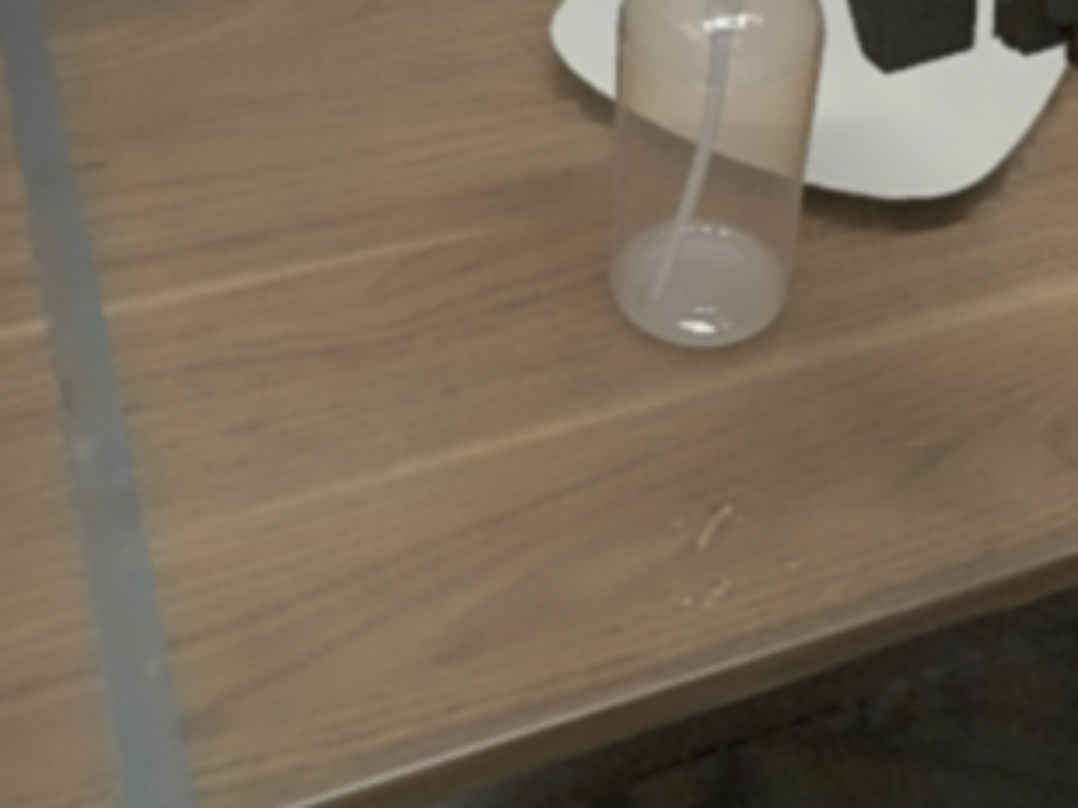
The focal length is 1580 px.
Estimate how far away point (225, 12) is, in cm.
71.4
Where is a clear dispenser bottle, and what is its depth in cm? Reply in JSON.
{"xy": [680, 278], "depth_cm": 56.9}
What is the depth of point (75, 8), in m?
0.71
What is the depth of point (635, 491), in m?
0.55
